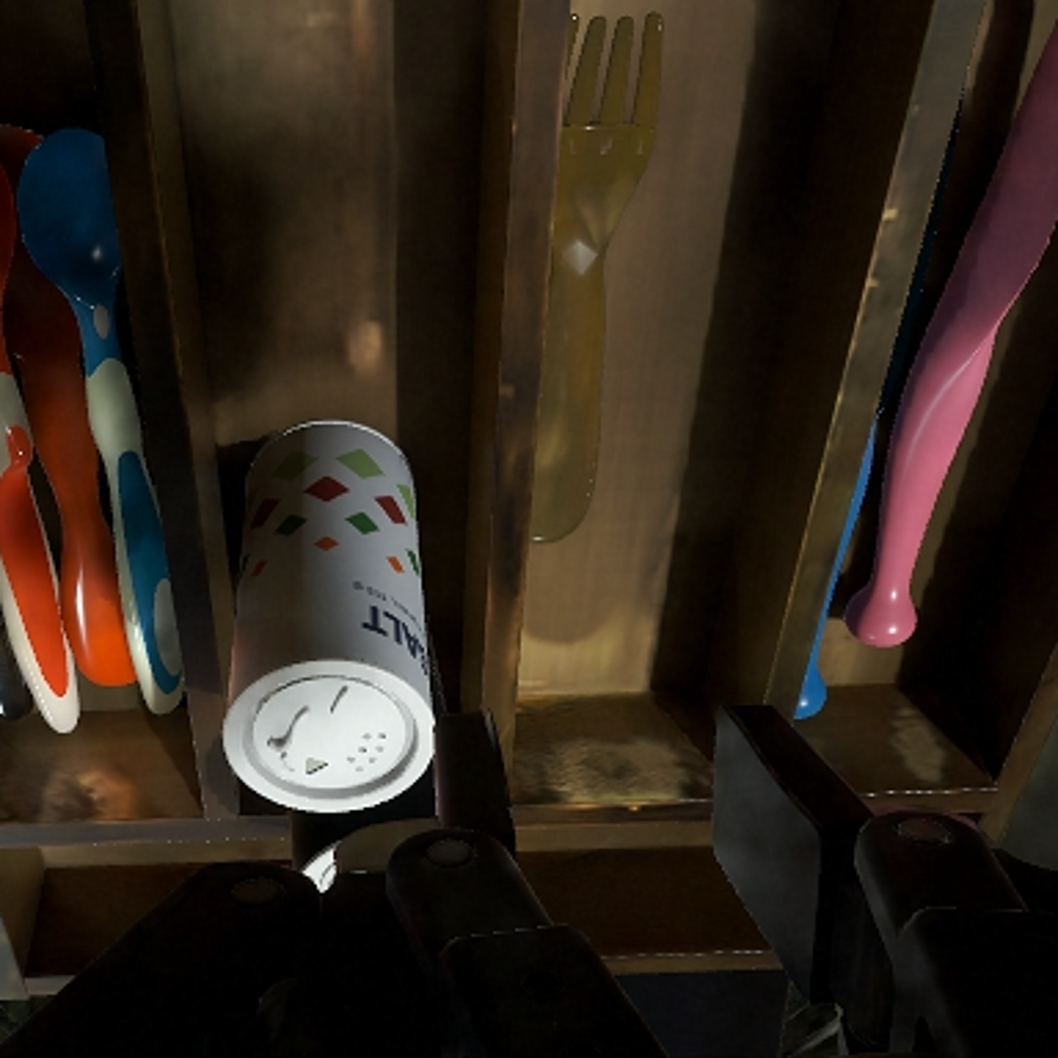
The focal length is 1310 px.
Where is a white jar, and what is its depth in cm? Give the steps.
Position in the image: (345, 602)
Opposite edges: (237, 608), (424, 623)
Size in the image = sqrt((424 - 237)^2 + (623 - 608)^2) = 188 px
Actual size: about 3.9 cm
Distance = focal length * actual size / size in the image = 1310 * 3.9 / 188 = 27.2 cm
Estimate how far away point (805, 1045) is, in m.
1.477
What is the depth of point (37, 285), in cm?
28.3
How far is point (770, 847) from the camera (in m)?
0.150
